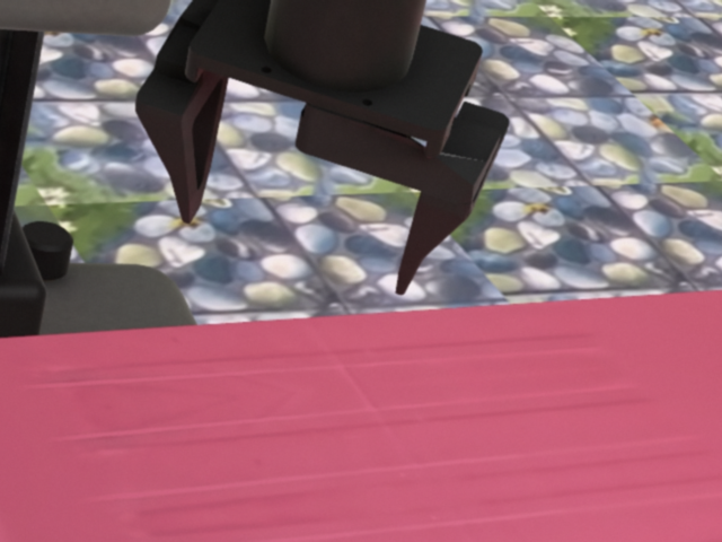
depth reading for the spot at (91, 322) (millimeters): 1655
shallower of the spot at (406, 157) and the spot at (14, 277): spot at (406, 157)
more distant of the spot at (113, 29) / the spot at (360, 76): spot at (113, 29)
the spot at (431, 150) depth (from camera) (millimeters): 876
